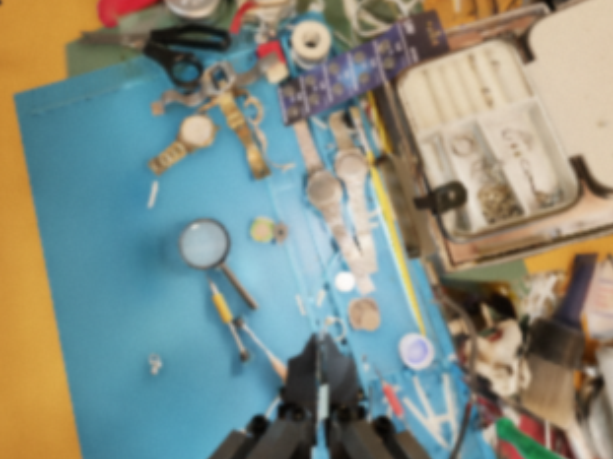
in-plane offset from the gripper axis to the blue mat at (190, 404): Left by 12 cm; down by 14 cm
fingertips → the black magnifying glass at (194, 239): 20 cm
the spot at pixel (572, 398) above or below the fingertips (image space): Below
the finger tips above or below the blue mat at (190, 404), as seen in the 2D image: Above
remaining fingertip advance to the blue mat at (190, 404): 11 cm
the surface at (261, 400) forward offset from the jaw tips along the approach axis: 11 cm
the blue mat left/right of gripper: Left
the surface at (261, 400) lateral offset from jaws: Left by 6 cm
